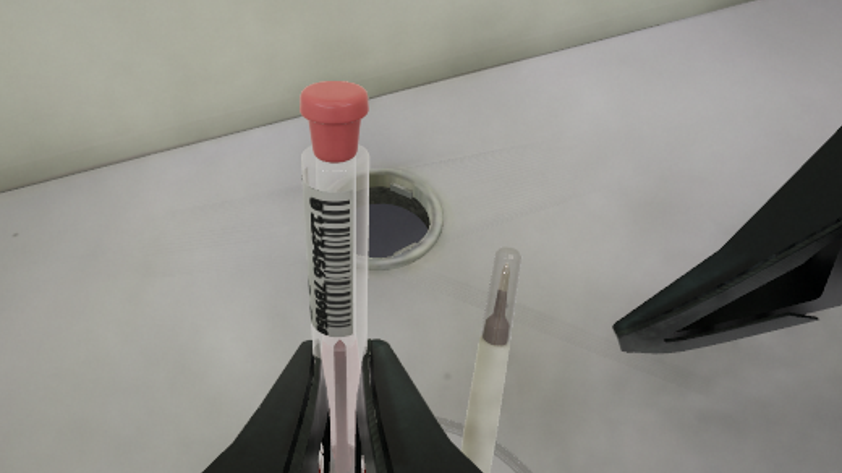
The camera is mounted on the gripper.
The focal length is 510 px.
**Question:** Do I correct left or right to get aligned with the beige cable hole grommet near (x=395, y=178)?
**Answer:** Confirmed: right.

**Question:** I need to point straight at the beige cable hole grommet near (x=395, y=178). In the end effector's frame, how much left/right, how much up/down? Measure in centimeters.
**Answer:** Move the gripper 3 cm right and 5 cm down.

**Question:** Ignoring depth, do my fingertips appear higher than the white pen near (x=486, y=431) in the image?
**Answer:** Yes.

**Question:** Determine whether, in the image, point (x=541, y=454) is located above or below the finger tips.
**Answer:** Point (x=541, y=454) appears below the finger tips in the image.

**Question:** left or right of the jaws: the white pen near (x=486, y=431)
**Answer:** Easy: right.

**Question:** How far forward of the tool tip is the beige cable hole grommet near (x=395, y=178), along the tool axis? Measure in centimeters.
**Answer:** 19 cm forward.

